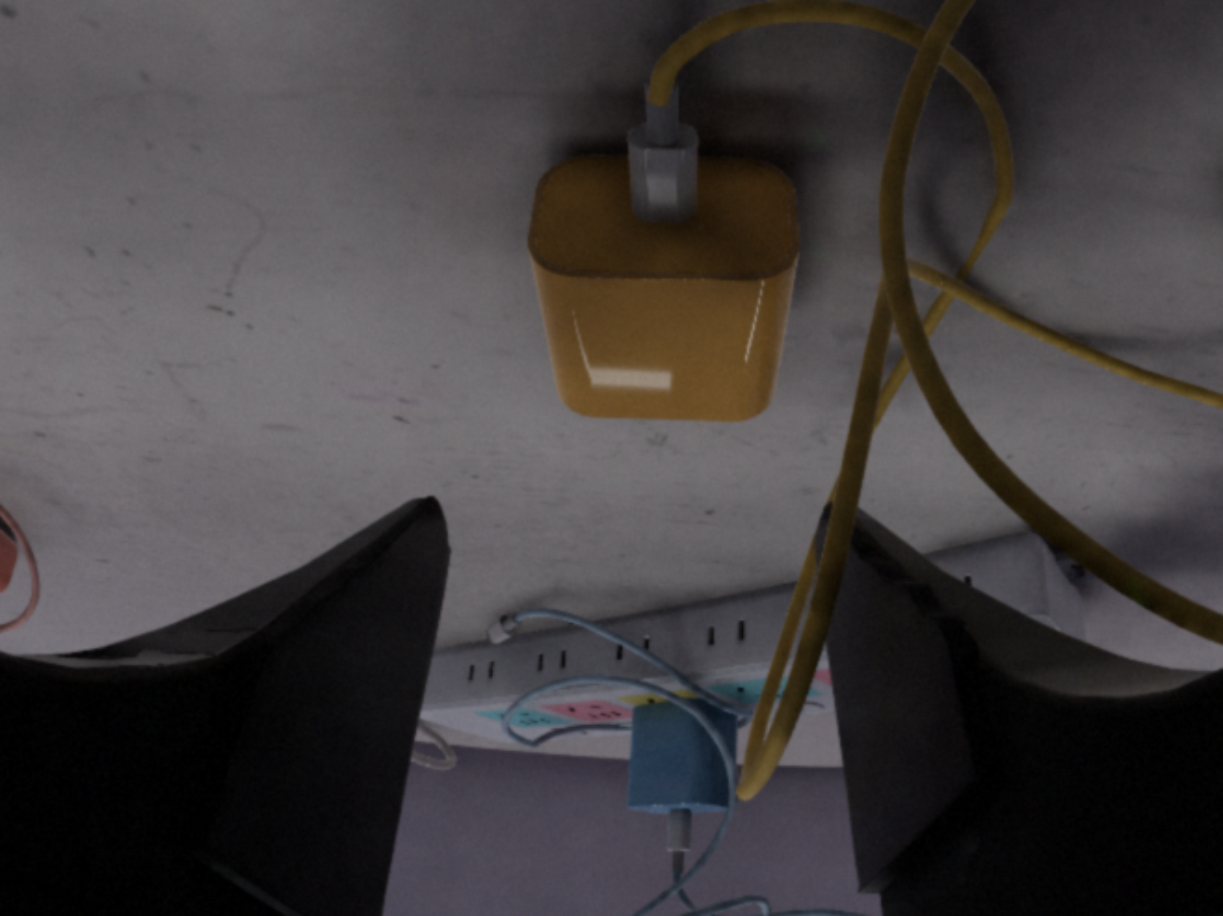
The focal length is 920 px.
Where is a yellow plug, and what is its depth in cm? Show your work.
Location: (690, 244)
Edge pixels: (527, 245), (799, 254)
Span in pixels = √((799 - 527)² + (254 - 245)²) = 272 px
Actual span ≈ 4.2 cm
Distance = focal length · actual span / span in pixels = 920 · 4.2 / 272 = 14.2 cm
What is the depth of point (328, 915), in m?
0.10
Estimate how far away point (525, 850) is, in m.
0.66
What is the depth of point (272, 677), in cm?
8.4
